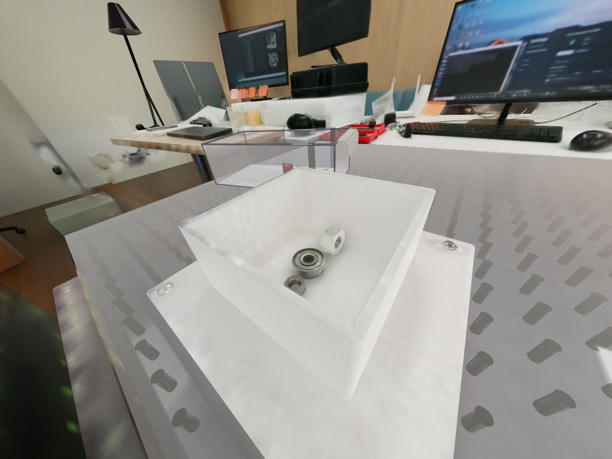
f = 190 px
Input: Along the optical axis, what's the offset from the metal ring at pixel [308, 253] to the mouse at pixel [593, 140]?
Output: about 12.3 inches
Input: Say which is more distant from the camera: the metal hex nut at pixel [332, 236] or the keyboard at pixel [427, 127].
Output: the keyboard
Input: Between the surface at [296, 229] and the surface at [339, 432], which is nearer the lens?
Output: the surface at [339, 432]
